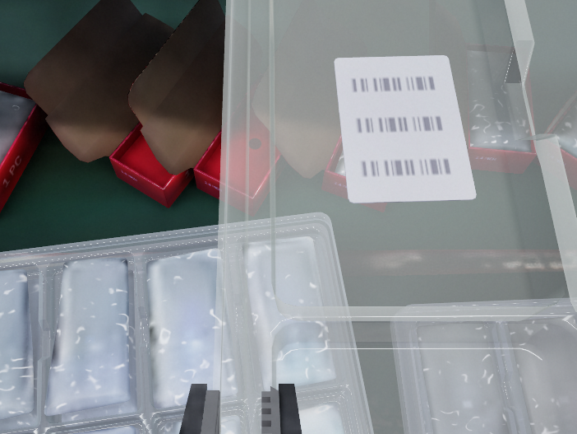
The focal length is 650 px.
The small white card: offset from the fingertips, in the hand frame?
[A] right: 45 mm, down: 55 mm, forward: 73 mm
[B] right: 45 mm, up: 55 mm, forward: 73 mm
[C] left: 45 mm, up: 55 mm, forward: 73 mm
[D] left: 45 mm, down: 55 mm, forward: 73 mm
[B]
